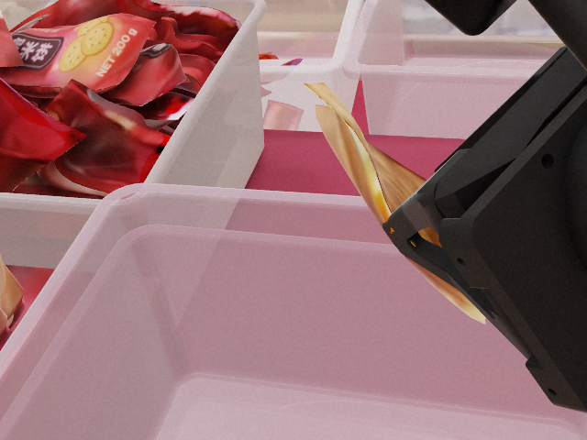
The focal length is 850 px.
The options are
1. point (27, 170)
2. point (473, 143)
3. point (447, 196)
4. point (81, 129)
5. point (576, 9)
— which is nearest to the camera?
point (576, 9)

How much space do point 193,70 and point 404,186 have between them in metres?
0.369

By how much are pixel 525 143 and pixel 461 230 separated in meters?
0.039

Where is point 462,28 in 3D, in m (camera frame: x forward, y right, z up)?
(0.198, 0.039, 0.044)

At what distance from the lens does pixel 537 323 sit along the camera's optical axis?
208 mm

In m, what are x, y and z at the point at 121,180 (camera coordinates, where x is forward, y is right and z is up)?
(0.584, -0.117, 0.027)

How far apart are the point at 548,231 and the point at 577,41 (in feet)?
0.151

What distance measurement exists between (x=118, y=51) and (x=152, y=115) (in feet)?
0.163

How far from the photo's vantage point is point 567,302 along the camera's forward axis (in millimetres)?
213

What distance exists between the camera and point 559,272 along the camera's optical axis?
21.2 centimetres

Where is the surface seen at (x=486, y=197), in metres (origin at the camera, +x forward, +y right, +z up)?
(0.205, 0.046, 0.005)

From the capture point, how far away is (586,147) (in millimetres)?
210

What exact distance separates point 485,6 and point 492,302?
0.292 ft

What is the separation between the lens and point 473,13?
19.2cm

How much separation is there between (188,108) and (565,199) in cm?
44.0

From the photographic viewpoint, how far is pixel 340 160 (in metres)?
0.316

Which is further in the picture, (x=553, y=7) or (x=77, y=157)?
(x=77, y=157)

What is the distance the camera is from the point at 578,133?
8.48 inches

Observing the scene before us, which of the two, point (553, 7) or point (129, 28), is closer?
point (553, 7)

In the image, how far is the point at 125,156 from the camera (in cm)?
60.2

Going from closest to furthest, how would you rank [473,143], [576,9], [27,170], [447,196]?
[576,9] → [447,196] → [473,143] → [27,170]

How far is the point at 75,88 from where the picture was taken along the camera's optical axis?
0.576m

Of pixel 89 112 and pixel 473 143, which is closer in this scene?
pixel 473 143
